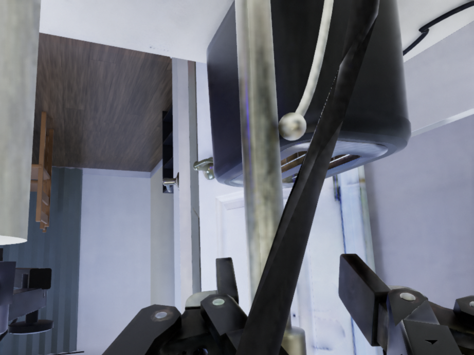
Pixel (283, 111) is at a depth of 12 in.
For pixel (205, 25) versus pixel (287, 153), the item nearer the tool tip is pixel (287, 153).
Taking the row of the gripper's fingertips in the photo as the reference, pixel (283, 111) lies above it.
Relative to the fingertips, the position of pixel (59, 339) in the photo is lower.
